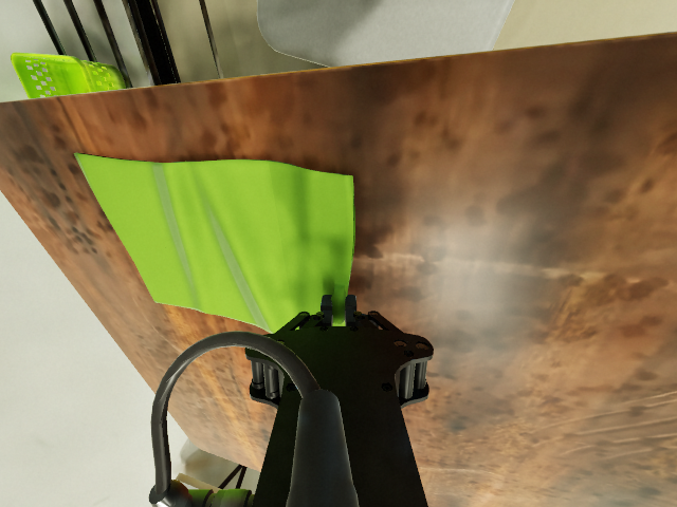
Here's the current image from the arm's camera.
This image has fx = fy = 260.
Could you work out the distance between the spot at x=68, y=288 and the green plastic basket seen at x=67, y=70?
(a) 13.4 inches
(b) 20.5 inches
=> b
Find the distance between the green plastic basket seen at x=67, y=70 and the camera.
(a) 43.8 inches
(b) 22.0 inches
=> b
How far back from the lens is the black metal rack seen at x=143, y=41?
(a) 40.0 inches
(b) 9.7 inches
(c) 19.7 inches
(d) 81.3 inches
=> c
